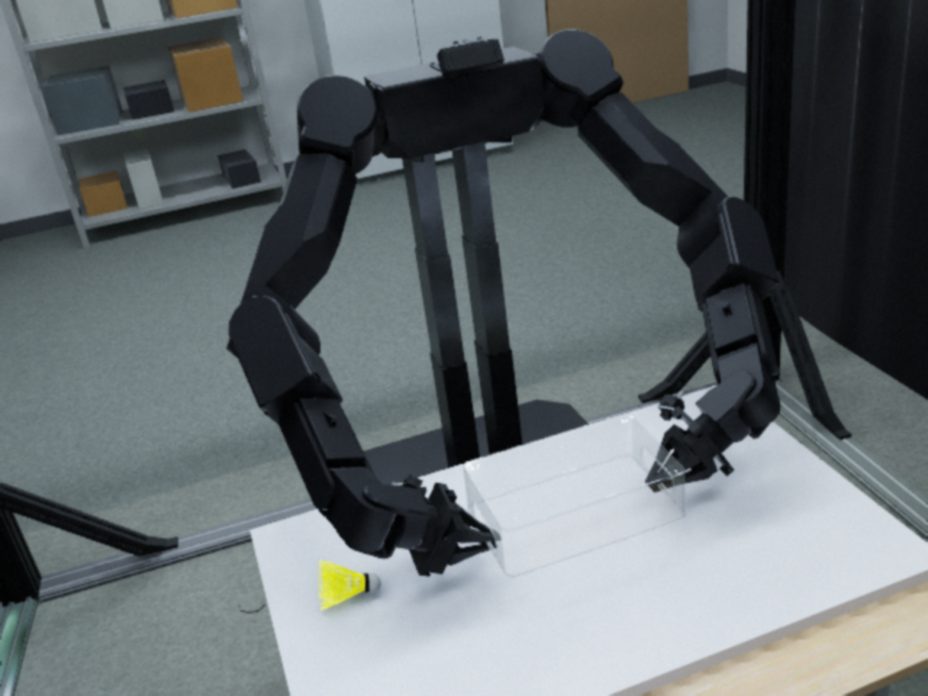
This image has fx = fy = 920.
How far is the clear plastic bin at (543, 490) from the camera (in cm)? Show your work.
Actual size ≈ 25.6 cm
Edges: (485, 521), (675, 458)
Size in the image = √((675 − 485)² + (521 − 458)²) = 200 px
Depth = focal length × actual size ÷ size in the image = 920 × 25.6 ÷ 200 = 117.8 cm
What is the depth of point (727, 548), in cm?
119.4
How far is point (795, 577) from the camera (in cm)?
113.4
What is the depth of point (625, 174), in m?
1.466
